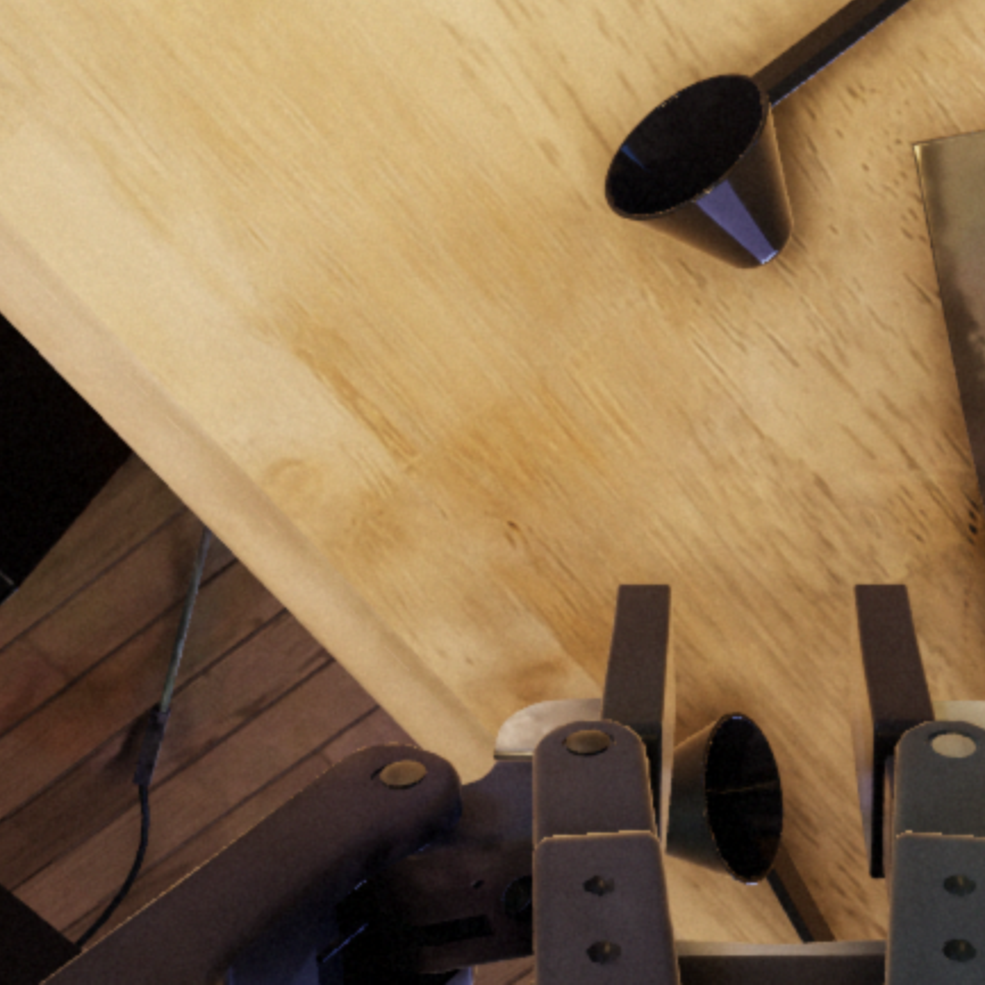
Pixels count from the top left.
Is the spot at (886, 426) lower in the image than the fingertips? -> No.
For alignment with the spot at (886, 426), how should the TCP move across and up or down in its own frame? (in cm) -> To center the spot at (886, 426) on the tool axis, the gripper moves 2.8 cm to the right and 1.5 cm down.
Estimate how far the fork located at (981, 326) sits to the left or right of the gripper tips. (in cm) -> 4.5 cm to the right, roughly.
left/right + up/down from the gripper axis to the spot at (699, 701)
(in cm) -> Move the gripper 1.1 cm to the left and 8.0 cm down.
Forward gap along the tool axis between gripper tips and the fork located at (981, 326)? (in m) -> Roughly 0.118 m.
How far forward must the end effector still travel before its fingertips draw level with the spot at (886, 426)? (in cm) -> About 12.3 cm.
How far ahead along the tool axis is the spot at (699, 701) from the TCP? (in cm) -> 12.3 cm ahead.
